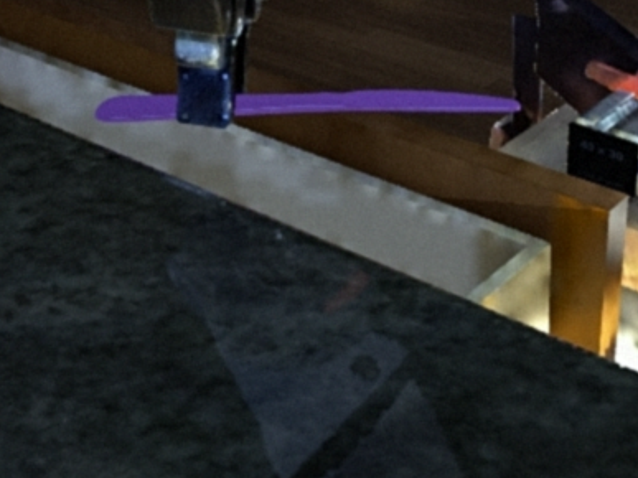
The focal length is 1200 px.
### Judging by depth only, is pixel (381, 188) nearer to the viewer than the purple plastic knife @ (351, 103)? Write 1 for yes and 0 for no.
0

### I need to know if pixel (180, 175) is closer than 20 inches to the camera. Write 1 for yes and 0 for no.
0

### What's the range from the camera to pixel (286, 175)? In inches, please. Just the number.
24.1

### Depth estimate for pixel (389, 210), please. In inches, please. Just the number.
22.4

